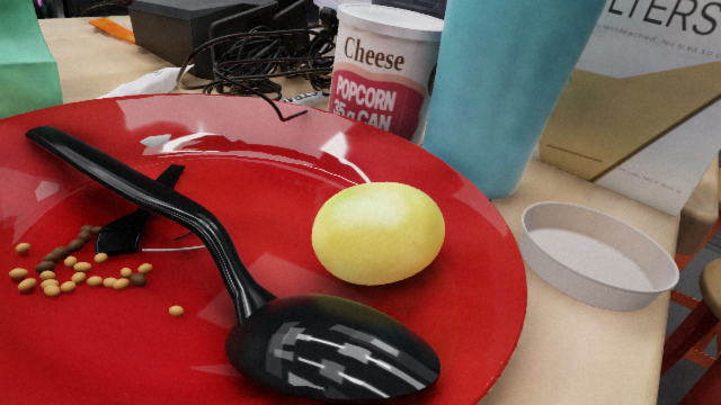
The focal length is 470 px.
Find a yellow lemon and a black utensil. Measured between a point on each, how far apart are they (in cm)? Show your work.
Yellow lemon: pixel (393, 227), depth ≈ 17.8 cm
Black utensil: pixel (125, 240), depth ≈ 19.7 cm
Difference across the image ≈ 11.2 cm
Depth difference = 19.7 - 17.8 = 1.9 cm
Distance = sqrt(difference across the image^2 + depth difference^2) = sqrt(11.2^2 + 1.9^2) = 11.4 cm
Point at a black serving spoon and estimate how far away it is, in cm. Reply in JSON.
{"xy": [311, 347], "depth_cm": 14.0}
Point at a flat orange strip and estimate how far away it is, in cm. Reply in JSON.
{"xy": [116, 32], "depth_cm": 47.0}
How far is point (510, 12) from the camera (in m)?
0.231
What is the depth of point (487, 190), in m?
0.288
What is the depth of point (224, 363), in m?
0.157
